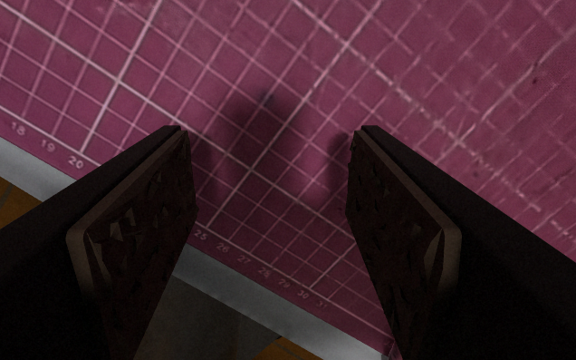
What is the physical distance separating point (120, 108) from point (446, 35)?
0.103m

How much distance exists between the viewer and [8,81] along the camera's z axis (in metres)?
0.094

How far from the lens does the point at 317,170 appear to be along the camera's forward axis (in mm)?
109

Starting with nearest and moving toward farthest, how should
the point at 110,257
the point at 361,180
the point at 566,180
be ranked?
the point at 110,257 → the point at 361,180 → the point at 566,180

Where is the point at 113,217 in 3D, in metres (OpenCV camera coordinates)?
(-0.023, 0.005, 0.041)

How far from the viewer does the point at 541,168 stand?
111mm

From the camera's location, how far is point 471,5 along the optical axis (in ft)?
0.290

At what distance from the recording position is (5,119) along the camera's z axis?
0.099 m

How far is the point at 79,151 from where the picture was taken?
0.104m

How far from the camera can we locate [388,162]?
0.182 ft

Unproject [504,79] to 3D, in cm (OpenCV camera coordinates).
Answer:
(6.7, -3.1, 9.8)

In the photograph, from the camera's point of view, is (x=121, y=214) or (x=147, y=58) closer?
(x=121, y=214)

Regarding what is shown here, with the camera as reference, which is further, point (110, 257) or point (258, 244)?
point (258, 244)

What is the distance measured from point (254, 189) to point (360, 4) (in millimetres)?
68

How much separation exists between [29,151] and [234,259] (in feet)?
0.270

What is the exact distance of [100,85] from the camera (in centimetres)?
9.5

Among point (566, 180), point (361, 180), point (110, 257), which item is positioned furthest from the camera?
point (566, 180)

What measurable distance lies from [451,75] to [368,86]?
1.01 inches

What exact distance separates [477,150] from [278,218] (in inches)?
2.89

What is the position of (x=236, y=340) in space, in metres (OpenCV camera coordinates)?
(-0.083, 0.258, 0.506)

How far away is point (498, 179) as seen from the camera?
0.369ft

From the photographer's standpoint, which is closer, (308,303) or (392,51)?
(392,51)

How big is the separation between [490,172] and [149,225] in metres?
0.112
